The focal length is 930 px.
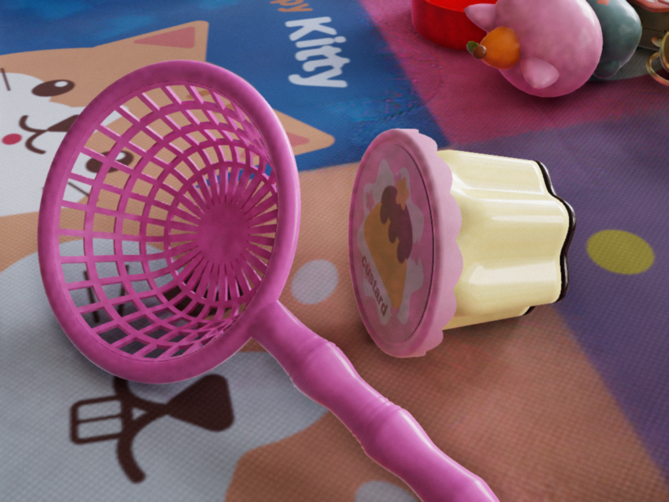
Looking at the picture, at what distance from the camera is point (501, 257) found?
0.22m

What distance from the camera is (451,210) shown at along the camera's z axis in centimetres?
20.7

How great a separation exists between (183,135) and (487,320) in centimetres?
9.7

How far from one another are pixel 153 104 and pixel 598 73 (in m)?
0.18

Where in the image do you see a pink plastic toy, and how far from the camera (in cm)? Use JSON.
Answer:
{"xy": [370, 415], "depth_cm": 19.7}

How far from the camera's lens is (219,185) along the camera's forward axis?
0.857 feet

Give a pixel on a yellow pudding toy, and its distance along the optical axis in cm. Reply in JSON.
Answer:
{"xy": [439, 239], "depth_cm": 20.6}

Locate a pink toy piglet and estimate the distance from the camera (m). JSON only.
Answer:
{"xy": [540, 32], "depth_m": 0.321}

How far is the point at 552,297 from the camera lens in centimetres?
23.1

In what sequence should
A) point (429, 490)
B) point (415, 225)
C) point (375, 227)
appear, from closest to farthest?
point (429, 490)
point (415, 225)
point (375, 227)

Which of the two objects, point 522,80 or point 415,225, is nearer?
point 415,225

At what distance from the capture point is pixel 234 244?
257mm

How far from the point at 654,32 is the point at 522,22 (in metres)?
0.07

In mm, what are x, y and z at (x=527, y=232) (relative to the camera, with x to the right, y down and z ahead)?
(46, -4, 222)

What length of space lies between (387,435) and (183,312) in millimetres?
86

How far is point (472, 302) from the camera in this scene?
0.722 feet

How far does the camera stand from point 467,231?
215 mm

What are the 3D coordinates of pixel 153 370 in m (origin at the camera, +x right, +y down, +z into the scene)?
(-0.044, 0.029, 0.227)

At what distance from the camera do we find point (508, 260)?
0.22 meters

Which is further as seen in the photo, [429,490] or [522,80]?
[522,80]
